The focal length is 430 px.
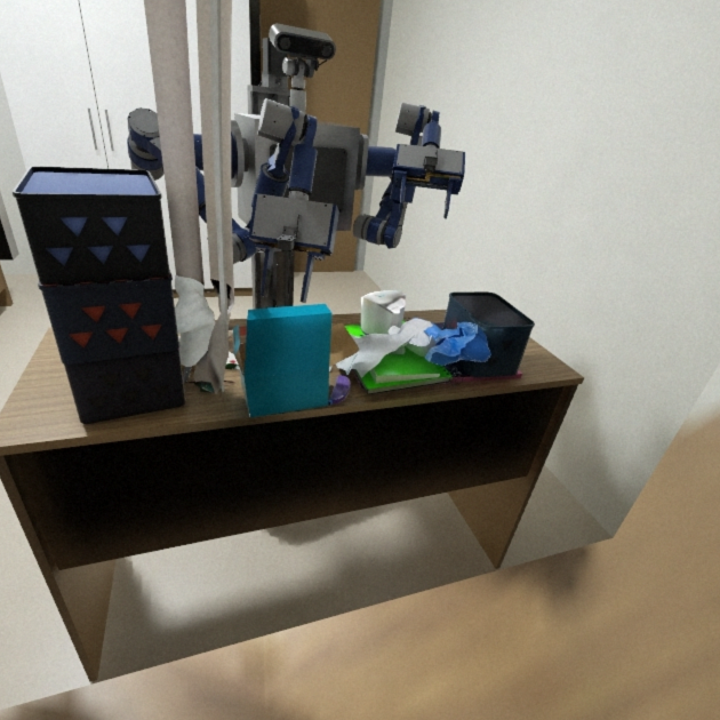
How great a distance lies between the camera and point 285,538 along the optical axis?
56.84 inches

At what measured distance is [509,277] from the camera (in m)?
2.012

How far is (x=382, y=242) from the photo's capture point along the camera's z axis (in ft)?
3.862

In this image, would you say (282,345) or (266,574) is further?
(266,574)

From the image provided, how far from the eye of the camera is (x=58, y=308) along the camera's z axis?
24.38 inches

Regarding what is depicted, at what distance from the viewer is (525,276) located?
1.911 metres

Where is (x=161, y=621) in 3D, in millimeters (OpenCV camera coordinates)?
(-540, 712, 1186)

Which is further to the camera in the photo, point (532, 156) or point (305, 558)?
point (532, 156)

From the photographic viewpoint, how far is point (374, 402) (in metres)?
0.878

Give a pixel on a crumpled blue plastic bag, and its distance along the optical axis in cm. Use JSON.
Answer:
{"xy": [465, 346], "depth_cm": 89.4}

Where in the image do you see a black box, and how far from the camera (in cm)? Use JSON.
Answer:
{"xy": [81, 388], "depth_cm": 70.2}

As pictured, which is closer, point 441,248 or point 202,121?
point 202,121

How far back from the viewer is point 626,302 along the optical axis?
145.7 centimetres

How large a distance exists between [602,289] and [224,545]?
1.560 meters

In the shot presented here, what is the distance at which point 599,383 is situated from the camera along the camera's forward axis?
5.206 feet

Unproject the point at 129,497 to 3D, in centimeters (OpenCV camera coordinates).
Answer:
(-44.3, 26.5, 83.6)

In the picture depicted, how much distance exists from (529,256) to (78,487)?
1.787 m

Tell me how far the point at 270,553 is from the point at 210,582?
0.621ft

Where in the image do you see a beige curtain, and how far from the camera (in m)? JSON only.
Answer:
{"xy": [168, 81], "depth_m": 0.604}

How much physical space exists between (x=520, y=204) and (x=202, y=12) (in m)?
1.629

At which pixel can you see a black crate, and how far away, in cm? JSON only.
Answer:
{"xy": [121, 263], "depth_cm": 63.4}
